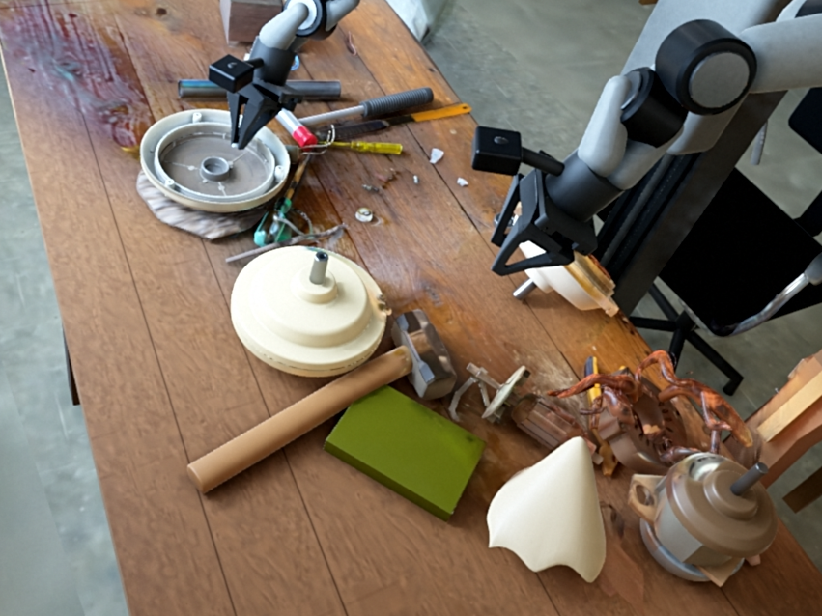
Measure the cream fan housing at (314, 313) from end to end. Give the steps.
Physical span ~ 17.9 cm
Opposite edges: (235, 282), (380, 340)
Span in the image = sqrt((380 - 235)**2 + (340 - 282)**2) = 156 px
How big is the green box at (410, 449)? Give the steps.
Physical span ~ 15.0 cm
Opposite edges: (345, 411), (467, 483)
Span in the image = sqrt((467 - 345)**2 + (483 - 411)**2) = 142 px
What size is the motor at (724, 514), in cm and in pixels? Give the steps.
Physical span ~ 13.3 cm
Opposite edges: (644, 541), (771, 499)
Span in the image = sqrt((771 - 644)**2 + (541 - 499)**2) = 134 px
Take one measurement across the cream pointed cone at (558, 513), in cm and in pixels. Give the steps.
Physical span ~ 11.3 cm
Opposite edges: (488, 525), (599, 507)
Span in the image = sqrt((599 - 488)**2 + (525 - 507)**2) = 112 px
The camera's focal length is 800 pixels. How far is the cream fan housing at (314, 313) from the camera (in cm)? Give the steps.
Depth = focal length * physical span / span in the image = 800 * 17.9 / 156 = 91.8 cm
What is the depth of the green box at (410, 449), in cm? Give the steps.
Depth = focal length * physical span / span in the image = 800 * 15.0 / 142 = 84.5 cm
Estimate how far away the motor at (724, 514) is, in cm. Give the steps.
Depth = focal length * physical span / span in the image = 800 * 13.3 / 134 = 79.4 cm
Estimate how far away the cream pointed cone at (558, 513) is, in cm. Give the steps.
Depth = focal length * physical span / span in the image = 800 * 11.3 / 112 = 80.7 cm
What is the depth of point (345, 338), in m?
0.90
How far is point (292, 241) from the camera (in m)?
1.03
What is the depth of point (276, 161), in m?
1.12
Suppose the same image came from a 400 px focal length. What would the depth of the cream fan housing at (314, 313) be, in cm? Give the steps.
Depth = focal length * physical span / span in the image = 400 * 17.9 / 156 = 45.9 cm
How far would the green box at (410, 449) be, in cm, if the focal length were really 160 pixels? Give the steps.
Depth = focal length * physical span / span in the image = 160 * 15.0 / 142 = 16.9 cm
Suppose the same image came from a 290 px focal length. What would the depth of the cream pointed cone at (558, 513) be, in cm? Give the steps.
Depth = focal length * physical span / span in the image = 290 * 11.3 / 112 = 29.3 cm
